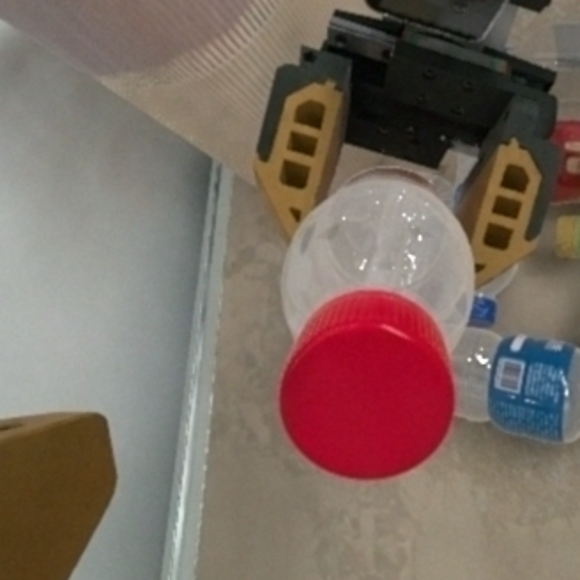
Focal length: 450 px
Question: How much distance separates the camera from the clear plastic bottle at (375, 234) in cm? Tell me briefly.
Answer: The range from the camera to the clear plastic bottle at (375, 234) is 10.7 centimetres.

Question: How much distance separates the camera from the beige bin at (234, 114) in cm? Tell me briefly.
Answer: The beige bin at (234, 114) is at a depth of 37.6 centimetres.

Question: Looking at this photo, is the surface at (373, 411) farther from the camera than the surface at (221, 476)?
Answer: nope

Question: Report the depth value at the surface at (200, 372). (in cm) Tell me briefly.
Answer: Seen from the camera, the surface at (200, 372) lies at a depth of 53.6 centimetres.

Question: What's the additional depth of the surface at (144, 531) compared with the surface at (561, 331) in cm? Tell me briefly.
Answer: The surface at (144, 531) sits deeper in the scene than the surface at (561, 331), by 21.2 centimetres.

